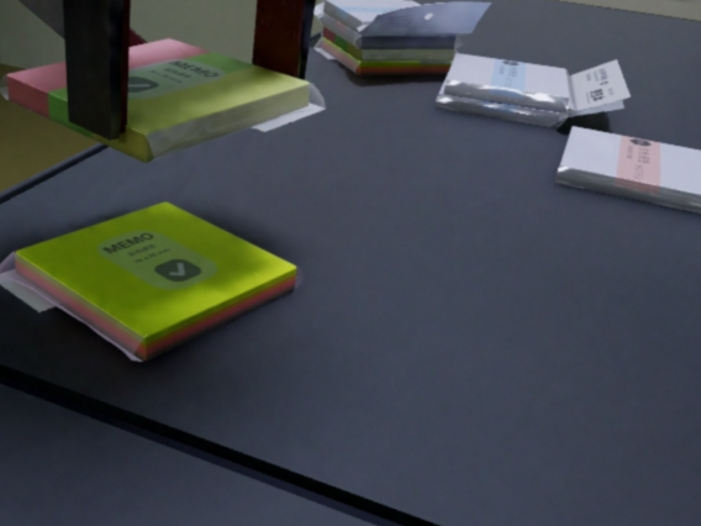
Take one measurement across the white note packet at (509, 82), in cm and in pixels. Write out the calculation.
Real size ≈ 11.3 cm
Endpoints: (445, 80), (626, 87)
Size in pixels = √((626 − 445)² + (87 − 80)²) = 181 px
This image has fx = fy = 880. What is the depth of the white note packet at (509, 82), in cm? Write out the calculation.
Distance from the camera = focal length × real size / size in pixels = 880 × 11.3 / 181 = 54.9 cm
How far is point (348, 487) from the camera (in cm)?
24.6
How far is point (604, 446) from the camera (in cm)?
27.1
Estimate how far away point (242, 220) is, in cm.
40.1
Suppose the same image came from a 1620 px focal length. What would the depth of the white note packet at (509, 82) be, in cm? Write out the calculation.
Distance from the camera = focal length × real size / size in pixels = 1620 × 11.3 / 181 = 101.1 cm
